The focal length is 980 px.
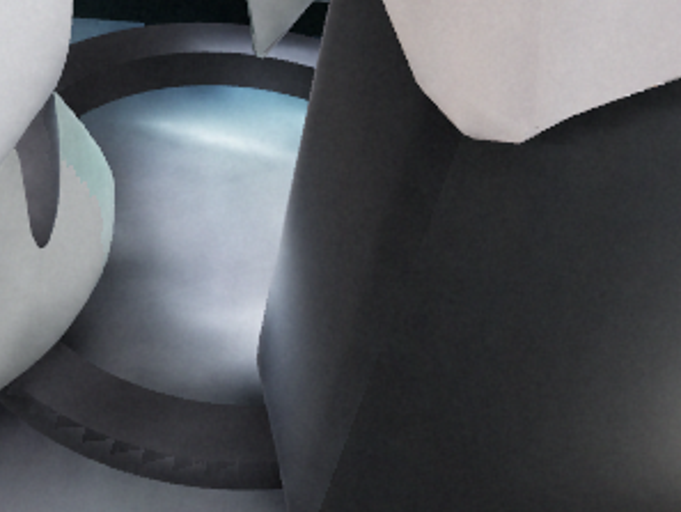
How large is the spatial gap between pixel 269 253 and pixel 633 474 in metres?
0.090

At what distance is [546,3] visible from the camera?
64 mm

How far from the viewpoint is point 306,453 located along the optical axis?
0.443 ft

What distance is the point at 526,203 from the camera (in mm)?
83

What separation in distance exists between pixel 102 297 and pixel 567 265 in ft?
0.352

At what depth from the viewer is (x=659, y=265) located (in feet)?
0.292

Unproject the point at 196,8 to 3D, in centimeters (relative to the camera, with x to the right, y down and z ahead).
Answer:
(-3.4, -5.8, 22.9)

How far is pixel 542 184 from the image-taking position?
0.268 feet

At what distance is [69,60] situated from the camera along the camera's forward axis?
0.204 m

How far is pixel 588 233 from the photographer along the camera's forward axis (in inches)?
3.38

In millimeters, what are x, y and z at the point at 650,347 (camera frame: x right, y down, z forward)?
(30, 9, 99)

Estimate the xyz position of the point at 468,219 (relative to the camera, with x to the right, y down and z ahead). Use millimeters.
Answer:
(11, -3, 87)

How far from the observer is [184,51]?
0.213m

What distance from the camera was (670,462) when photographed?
0.116 m
